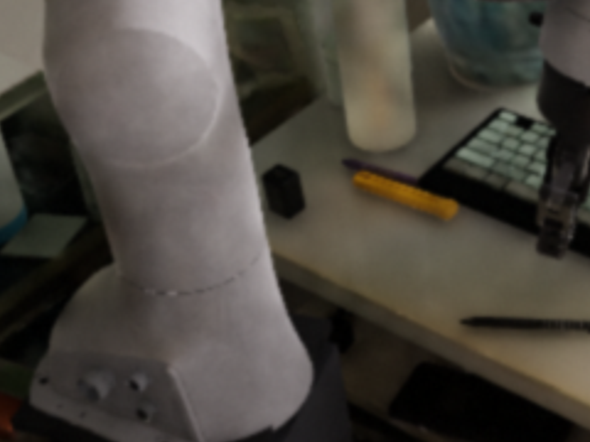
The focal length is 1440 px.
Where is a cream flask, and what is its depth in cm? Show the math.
Pixel: (377, 96)
Edge pixels: (334, 28), (405, 21)
Span in pixels = √((405 - 334)² + (28 - 21)²) = 71 px
Real span ≈ 6.3 cm
Depth = focal length · real span / span in pixels = 1440 · 6.3 / 71 = 127.8 cm
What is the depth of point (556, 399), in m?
1.103
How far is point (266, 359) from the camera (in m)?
1.066
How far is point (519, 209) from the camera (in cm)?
125.1
